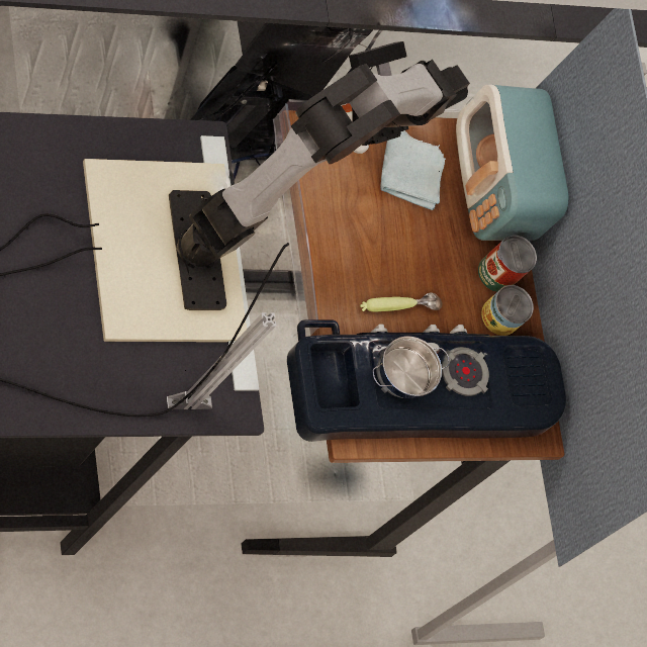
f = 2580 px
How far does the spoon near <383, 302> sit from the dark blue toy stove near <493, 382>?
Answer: 0.22 m
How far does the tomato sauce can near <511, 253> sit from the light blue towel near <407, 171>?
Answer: 0.22 m
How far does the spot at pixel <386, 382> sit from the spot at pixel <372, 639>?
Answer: 0.82 m
